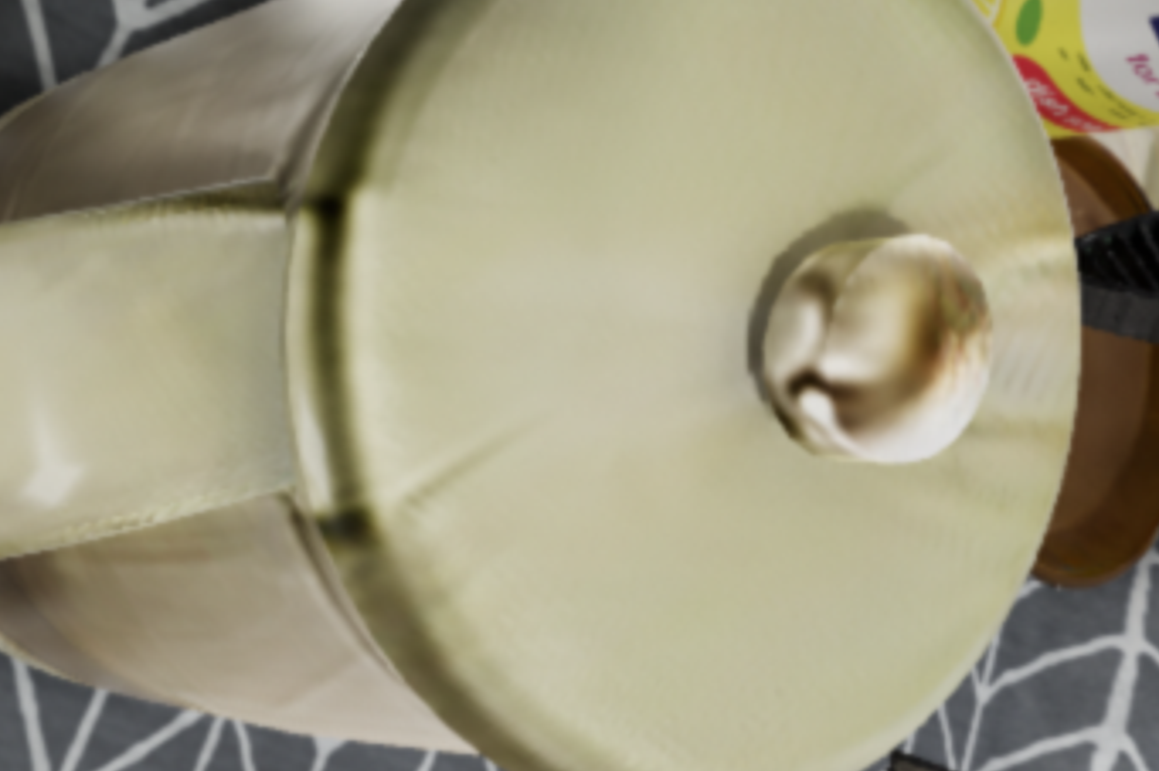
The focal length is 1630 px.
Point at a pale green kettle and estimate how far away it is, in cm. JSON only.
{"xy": [154, 409], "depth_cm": 17.4}
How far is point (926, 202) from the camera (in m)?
0.233
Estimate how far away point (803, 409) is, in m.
0.196
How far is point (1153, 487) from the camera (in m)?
0.529
